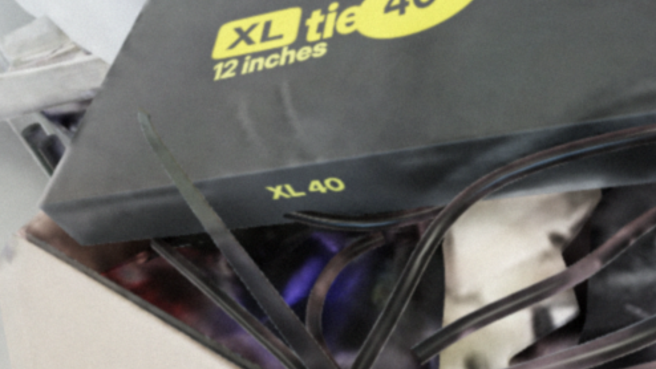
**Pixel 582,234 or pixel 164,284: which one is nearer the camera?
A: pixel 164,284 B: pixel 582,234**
B

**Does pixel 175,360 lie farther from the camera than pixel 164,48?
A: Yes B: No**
B

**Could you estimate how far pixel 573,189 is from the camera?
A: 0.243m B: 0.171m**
A

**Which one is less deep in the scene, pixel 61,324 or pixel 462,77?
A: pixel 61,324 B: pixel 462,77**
B

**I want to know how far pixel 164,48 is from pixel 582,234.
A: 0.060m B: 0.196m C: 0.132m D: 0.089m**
B

